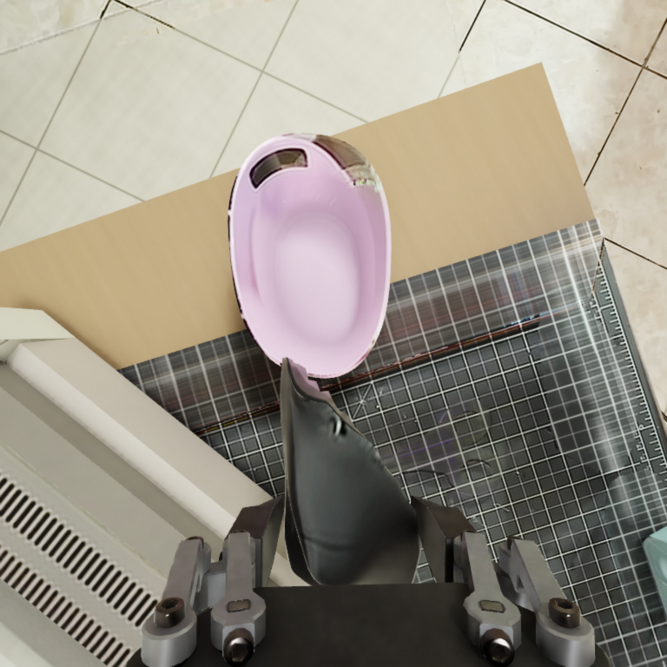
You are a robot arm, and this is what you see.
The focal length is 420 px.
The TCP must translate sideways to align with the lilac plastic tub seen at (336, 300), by 0.4 cm to the left.
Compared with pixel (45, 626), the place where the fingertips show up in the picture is higher.
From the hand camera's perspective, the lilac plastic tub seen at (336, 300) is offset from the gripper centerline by 10.8 cm up.
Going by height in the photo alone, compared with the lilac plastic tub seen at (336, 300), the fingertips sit lower.
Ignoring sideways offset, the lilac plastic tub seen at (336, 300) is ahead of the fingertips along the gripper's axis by 12.9 cm.
